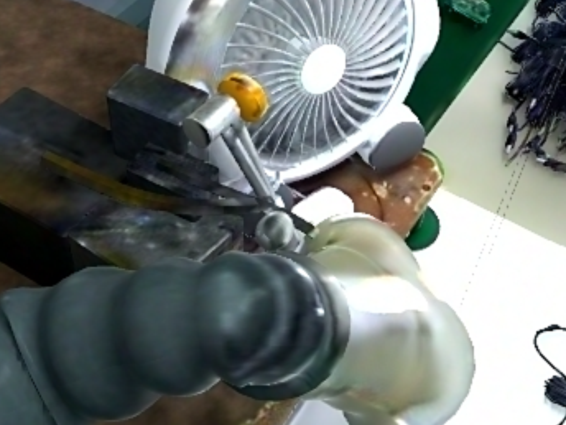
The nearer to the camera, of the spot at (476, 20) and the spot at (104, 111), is the spot at (104, 111).
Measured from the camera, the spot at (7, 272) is 742 millimeters away.
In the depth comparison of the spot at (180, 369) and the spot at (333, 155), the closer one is the spot at (180, 369).
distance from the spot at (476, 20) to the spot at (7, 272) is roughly 722 millimeters
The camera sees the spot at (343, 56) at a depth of 736 millimeters.
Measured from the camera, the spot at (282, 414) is 666 millimeters away.
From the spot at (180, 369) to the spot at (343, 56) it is 377 millimeters.
